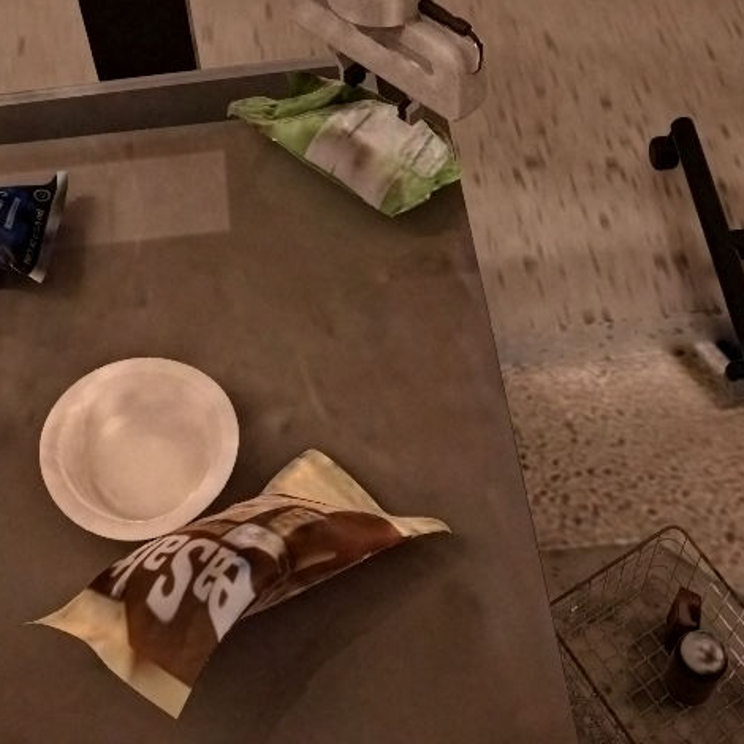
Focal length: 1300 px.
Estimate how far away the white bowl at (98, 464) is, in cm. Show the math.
Actual size ≈ 15.1 cm
Edges: (68, 517), (209, 376)
Apparent size = √((209 − 68)² + (517 − 376)²) = 199 px
Distance = focal length × actual size / apparent size = 1300 × 15.1 / 199 = 98.6 cm
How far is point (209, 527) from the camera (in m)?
0.87
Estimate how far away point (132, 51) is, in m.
1.80
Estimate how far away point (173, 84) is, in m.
1.44
